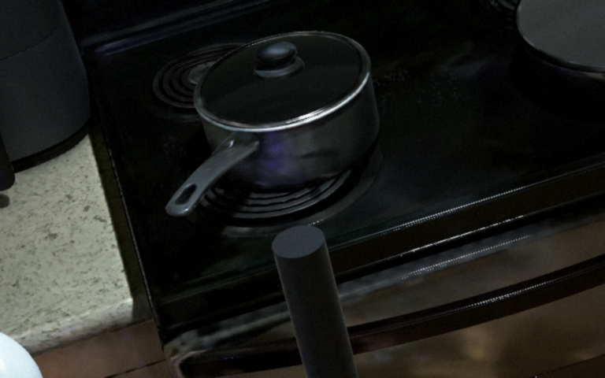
What's the camera's distance to the pot near x=287, y=160 (m)?
Somewhere near 1.87 m.
Estimate the real-world distance between pixel x=28, y=116 and the pot near x=287, y=160. Report lengths in m.
Roughly 0.40 m.
what depth is pixel x=146, y=133 at
Report lengths in m.
2.08 m, roughly.
